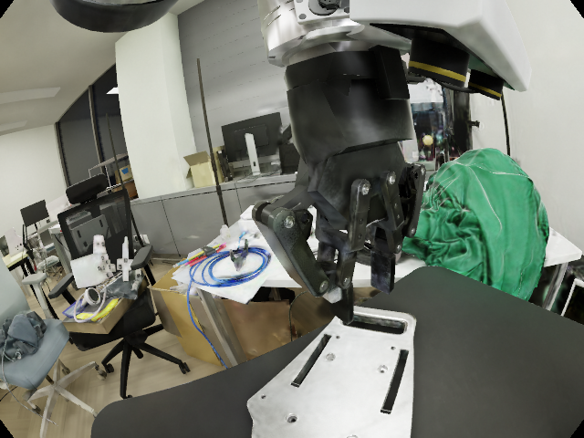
what depth is the grey chair at pixel (52,348) at
Give it in millimeters.
625 millimetres
what depth is the silver metal plate at pixel (366,372) at
Give it in millimeters.
244 millimetres
what depth is the shallow cardboard box at pixel (83,314) at
Give it in millimeters.
773 millimetres
what depth is the screen at pixel (243,144) at
Give it in millimeters.
1941 millimetres
